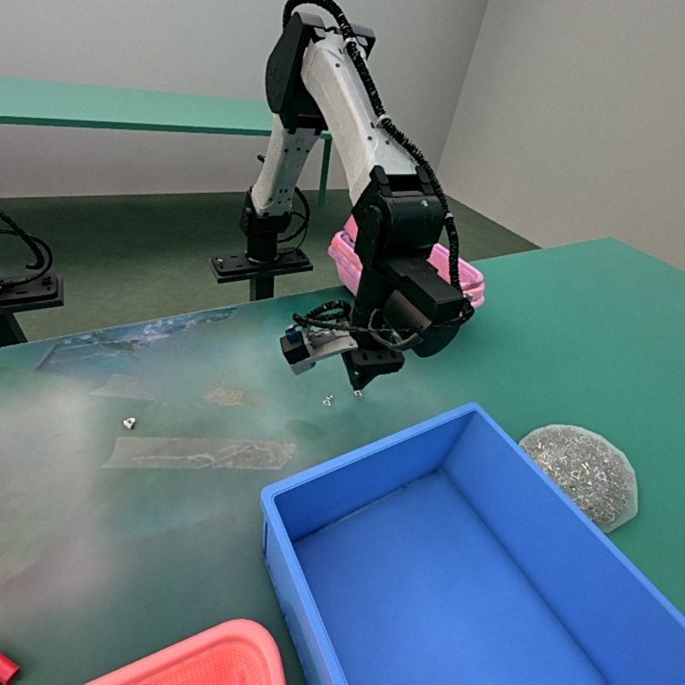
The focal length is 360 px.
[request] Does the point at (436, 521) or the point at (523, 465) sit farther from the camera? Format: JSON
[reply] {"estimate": "point at (436, 521)"}
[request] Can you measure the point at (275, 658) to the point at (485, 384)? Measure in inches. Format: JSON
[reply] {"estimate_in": 19.3}
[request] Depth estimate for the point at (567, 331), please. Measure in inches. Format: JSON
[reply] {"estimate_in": 31.2}
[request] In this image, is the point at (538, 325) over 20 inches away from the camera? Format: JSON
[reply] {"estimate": true}
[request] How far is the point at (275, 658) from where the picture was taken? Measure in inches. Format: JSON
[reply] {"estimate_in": 10.2}
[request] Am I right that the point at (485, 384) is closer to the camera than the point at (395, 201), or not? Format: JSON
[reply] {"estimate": false}
